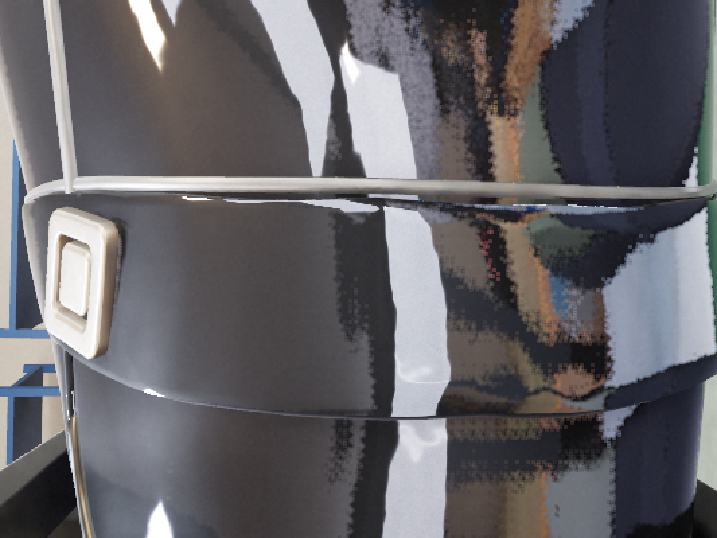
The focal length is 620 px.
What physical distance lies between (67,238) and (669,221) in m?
0.060

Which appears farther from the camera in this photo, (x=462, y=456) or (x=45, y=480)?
(x=45, y=480)

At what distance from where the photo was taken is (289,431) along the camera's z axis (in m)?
0.054

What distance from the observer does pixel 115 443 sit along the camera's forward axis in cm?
6.3

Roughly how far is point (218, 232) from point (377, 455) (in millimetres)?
24

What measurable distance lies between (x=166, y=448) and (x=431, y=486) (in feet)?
0.083

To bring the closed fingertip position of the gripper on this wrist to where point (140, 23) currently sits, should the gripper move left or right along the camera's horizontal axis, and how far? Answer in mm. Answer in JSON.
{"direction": "left", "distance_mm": 17}

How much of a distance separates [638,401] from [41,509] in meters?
0.073

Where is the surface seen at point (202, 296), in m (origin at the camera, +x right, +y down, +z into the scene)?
(-0.014, 0.003, 0.056)

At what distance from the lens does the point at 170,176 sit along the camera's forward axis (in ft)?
0.190

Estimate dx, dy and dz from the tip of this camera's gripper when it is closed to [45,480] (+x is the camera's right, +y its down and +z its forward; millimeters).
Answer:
(-38, -1, -28)

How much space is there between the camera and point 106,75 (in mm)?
60

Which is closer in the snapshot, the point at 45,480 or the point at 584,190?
the point at 584,190

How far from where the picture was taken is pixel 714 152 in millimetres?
289

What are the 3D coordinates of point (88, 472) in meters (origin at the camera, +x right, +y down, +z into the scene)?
(-0.029, 0.022, 0.067)

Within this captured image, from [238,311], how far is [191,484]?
17 millimetres

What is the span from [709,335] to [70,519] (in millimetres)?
91

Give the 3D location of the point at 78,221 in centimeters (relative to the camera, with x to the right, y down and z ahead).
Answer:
(-2.8, -0.5, 6.2)

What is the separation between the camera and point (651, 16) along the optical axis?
61 mm

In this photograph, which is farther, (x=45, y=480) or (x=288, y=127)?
(x=45, y=480)

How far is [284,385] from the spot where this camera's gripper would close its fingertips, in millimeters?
59

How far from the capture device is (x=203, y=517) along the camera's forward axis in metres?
0.055

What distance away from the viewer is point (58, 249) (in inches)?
2.60

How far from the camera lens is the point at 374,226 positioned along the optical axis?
52 millimetres
